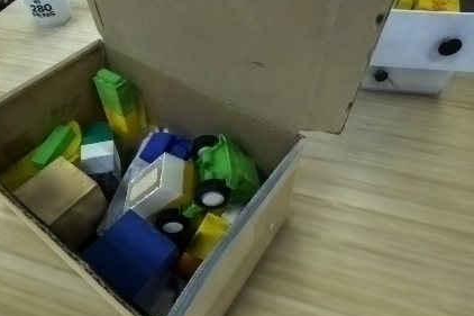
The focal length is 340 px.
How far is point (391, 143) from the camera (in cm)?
37.8
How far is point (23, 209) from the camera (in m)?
0.22
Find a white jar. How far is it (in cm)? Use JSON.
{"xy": [46, 14], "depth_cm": 53.8}
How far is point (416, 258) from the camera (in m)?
0.29
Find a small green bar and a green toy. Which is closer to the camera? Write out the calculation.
Small green bar: at (57, 138), depth ≈ 32.6 cm
Green toy: at (225, 184), depth ≈ 25.2 cm
Depths: 25.2 < 32.6
Answer: green toy
